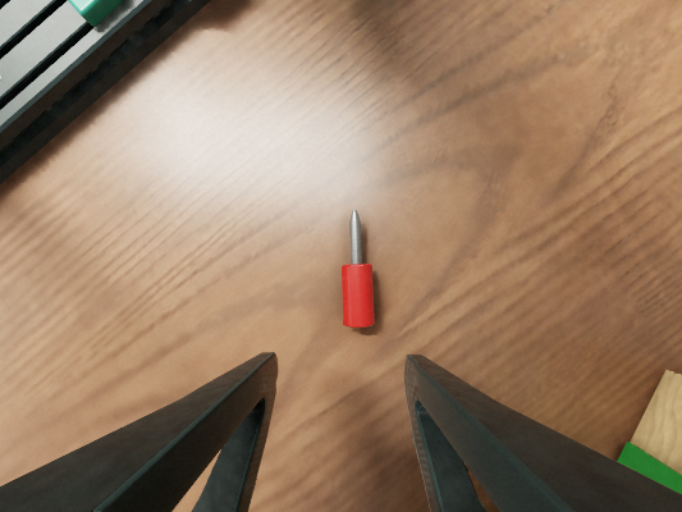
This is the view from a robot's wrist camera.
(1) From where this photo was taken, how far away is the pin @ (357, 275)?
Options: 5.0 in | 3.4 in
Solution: 5.0 in
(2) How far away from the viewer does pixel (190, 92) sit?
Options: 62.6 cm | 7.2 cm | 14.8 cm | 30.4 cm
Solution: 14.8 cm
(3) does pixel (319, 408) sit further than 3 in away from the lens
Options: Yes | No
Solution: Yes
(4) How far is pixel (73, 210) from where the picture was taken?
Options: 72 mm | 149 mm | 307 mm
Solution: 149 mm
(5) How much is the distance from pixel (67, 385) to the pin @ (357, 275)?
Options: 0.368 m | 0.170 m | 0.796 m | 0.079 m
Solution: 0.170 m
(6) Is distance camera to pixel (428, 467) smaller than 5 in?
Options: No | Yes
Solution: Yes
